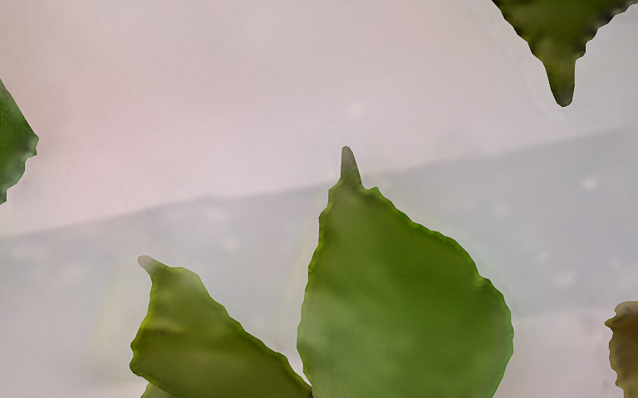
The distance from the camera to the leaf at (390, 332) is 460 millimetres.
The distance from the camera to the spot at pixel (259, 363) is 471 millimetres.
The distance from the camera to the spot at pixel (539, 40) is 434 millimetres.
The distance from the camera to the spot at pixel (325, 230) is 469 millimetres.
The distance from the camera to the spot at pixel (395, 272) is 464 millimetres.
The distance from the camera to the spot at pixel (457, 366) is 461 millimetres.
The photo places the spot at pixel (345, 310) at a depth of 466 millimetres.
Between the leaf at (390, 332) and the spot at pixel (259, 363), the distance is 34 millimetres.
